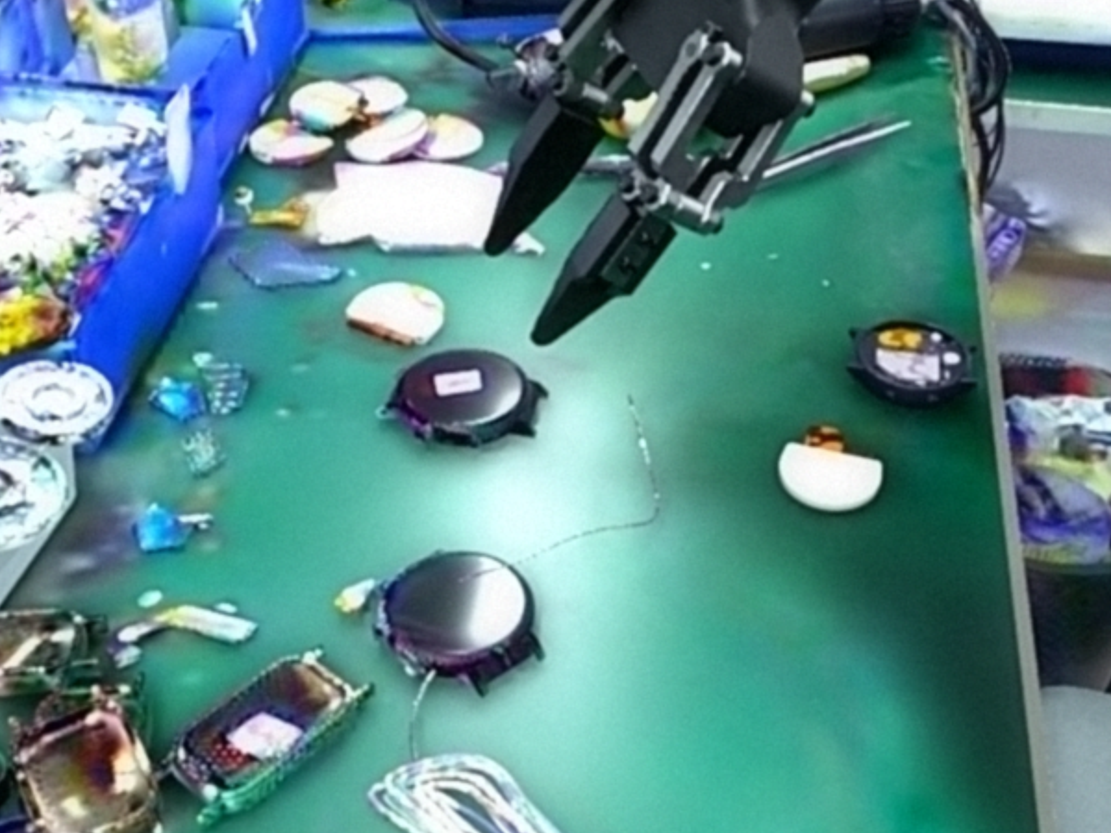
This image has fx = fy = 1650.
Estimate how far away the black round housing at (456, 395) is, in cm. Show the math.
Physical span ≈ 4.9 cm
Edge pixels: (392, 390), (536, 403)
Span in the image = √((536 − 392)² + (403 − 390)²) = 145 px
Depth = focal length × physical span ÷ span in the image = 1650 × 4.9 ÷ 145 = 55.8 cm
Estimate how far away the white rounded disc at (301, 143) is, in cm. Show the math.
Physical span ≈ 3.3 cm
Edge pixels: (249, 143), (330, 143)
Span in the image = 330 − 249 = 81 px
Depth = focal length × physical span ÷ span in the image = 1650 × 3.3 ÷ 81 = 67.2 cm
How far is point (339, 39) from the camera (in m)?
0.777
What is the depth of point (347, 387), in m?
0.582
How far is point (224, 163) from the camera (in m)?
0.679
